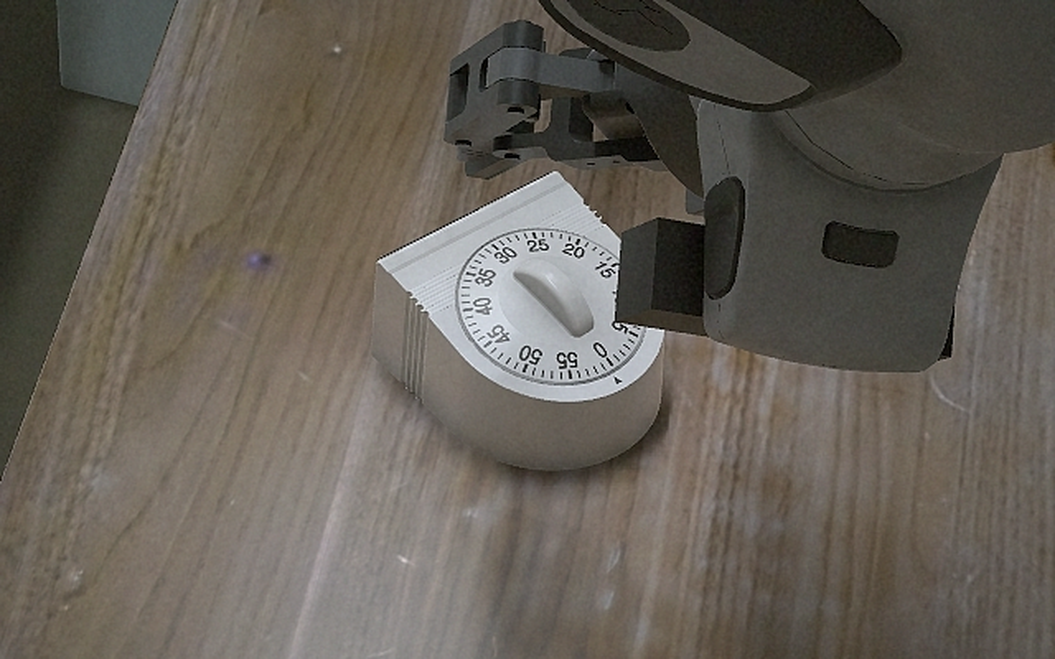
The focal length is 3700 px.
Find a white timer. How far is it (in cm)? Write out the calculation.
Position in the image: (551, 340)
Edge pixels: (456, 219), (581, 467)
Span in pixels = √((581 - 456)² + (467 - 219)²) = 278 px
True span ≈ 9.5 cm
Distance from the camera = focal length × true span / span in pixels = 3700 × 9.5 / 278 = 126.4 cm
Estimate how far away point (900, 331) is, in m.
0.980
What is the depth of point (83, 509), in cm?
121.2
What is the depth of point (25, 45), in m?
2.697
